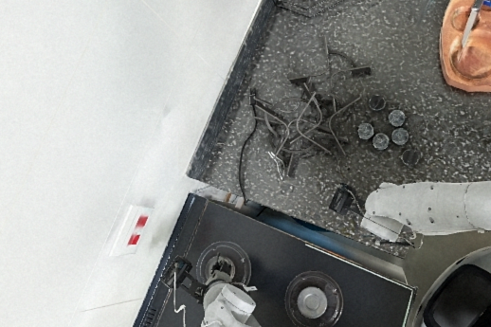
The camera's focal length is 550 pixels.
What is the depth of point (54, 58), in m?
0.823
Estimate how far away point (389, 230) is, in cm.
105.8
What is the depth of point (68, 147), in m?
0.930
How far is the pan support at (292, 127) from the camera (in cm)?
141.8
